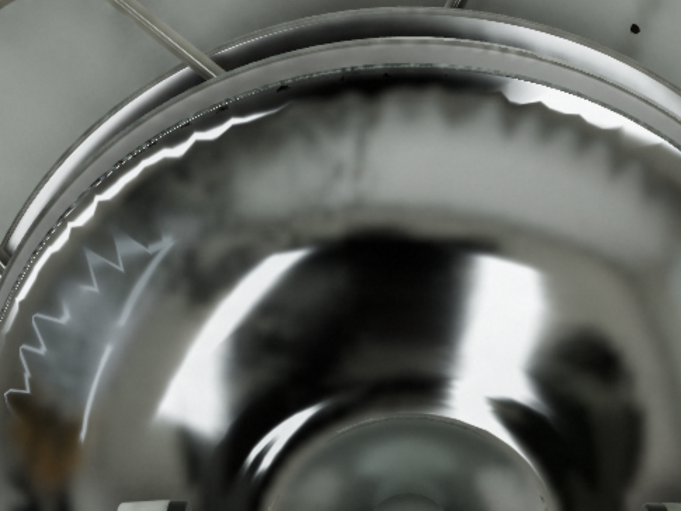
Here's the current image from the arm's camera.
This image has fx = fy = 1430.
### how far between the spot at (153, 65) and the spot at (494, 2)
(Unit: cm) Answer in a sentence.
The spot at (153, 65) and the spot at (494, 2) sit about 4.4 cm from each other.

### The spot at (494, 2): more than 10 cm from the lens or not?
yep

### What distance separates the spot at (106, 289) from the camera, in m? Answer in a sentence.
The spot at (106, 289) appears at a camera distance of 0.147 m.

